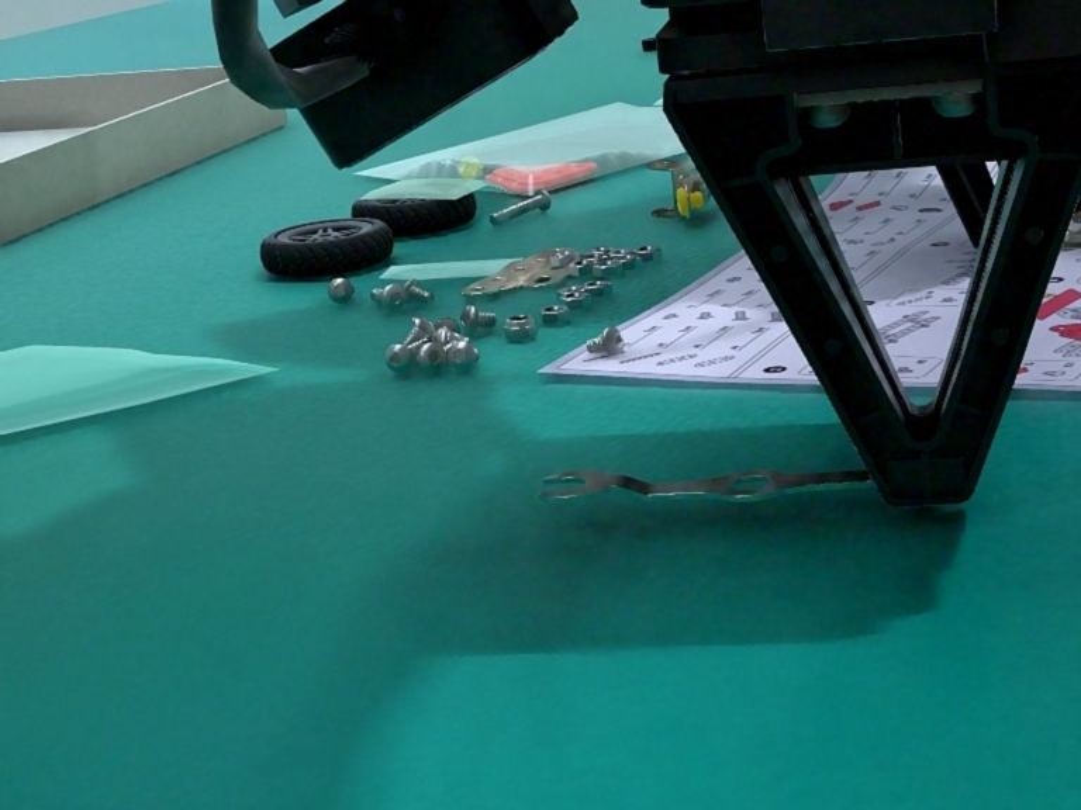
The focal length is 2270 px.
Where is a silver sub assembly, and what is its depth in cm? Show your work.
Location: (684, 183)
Edge pixels: (679, 160), (679, 216)
Apparent size = 216 - 160 = 56 px
True size ≈ 1.6 cm
Depth = focal length * true size / apparent size = 2270 * 1.6 / 56 = 64.9 cm
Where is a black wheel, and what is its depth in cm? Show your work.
Location: (290, 246)
Edge pixels: (260, 257), (392, 238)
Apparent size = sqrt((392 - 260)^2 + (257 - 238)^2) = 133 px
True size ≈ 3.6 cm
Depth = focal length * true size / apparent size = 2270 * 3.6 / 133 = 61.4 cm
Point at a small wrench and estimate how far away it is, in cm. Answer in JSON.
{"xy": [614, 484], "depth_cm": 38.3}
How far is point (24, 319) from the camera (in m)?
0.596
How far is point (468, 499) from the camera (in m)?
0.409
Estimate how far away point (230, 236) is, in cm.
67.7
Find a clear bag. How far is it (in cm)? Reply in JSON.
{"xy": [30, 384], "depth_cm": 50.2}
